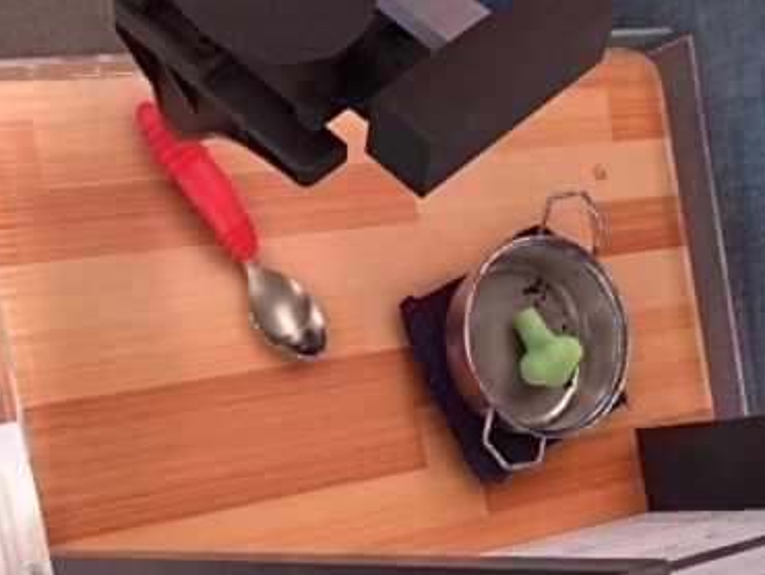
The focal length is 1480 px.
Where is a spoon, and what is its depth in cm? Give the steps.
Pixel: (302, 317)
Edge pixels: (143, 101), (314, 357)
Size in pixels = √((314 - 143)² + (357 - 101)²) = 308 px
Actual size ≈ 13.5 cm
Depth = focal length · actual size / size in pixels = 1480 · 13.5 / 308 = 64.9 cm
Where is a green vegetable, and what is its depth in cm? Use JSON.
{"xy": [538, 365], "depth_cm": 71.5}
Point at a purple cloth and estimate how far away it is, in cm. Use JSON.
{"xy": [426, 317], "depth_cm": 71.4}
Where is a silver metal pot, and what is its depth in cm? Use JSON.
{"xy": [505, 391], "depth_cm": 73.4}
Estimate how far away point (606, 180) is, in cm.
78.7
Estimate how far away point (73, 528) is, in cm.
63.1
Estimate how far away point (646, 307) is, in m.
0.80
